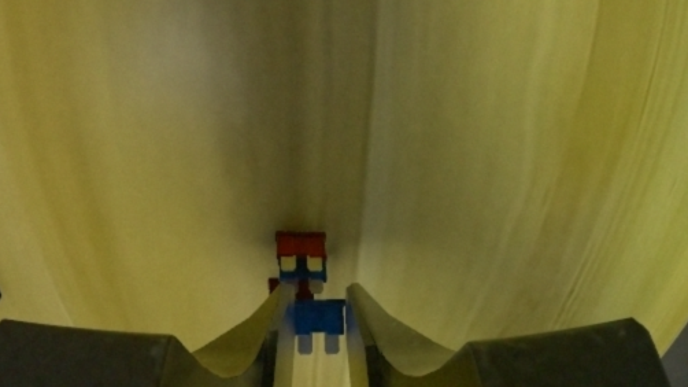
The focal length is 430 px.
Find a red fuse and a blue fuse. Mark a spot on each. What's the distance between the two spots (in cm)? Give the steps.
Red fuse: pixel (306, 240), depth: about 15.9 cm
Blue fuse: pixel (318, 310), depth: about 14.6 cm
Offset across the image: about 2.4 cm
Depth offset = 15.9 - 14.6 = 1.3 cm
Total distance = sqrt(offset across the image^2 + depth offset^2) = sqrt(2.4^2 + 1.3^2) = 2.7 cm
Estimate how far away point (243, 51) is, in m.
0.125
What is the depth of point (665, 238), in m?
0.178
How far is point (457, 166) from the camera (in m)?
0.150
